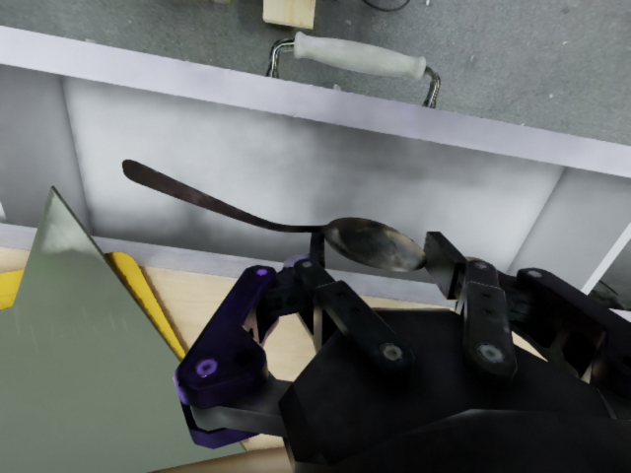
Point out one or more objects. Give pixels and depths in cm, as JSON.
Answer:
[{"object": "spoon", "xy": [351, 240], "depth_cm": 16.6}, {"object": "yellow envelope", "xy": [126, 266], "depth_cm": 18.3}]

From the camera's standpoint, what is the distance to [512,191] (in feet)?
1.039

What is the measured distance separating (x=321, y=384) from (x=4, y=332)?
254 millimetres

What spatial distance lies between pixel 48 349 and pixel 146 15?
1024 mm

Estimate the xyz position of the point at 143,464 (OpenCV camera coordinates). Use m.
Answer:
(-0.169, 0.224, 0.275)

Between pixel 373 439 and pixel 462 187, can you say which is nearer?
pixel 373 439

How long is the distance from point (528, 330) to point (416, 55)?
3.312 ft

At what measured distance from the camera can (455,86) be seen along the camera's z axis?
3.035 ft

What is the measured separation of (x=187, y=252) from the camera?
21.3 centimetres

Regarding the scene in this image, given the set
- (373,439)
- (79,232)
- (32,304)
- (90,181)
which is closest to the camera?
(373,439)

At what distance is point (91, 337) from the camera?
0.201 meters

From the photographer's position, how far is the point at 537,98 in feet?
3.092

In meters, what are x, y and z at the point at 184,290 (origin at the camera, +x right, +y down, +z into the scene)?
(-0.093, 0.038, 0.199)

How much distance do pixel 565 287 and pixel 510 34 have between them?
111.4 cm

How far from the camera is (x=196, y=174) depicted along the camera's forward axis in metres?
0.306

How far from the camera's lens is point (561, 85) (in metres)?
0.926

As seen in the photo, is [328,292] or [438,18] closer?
[328,292]

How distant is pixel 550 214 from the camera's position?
1.031ft
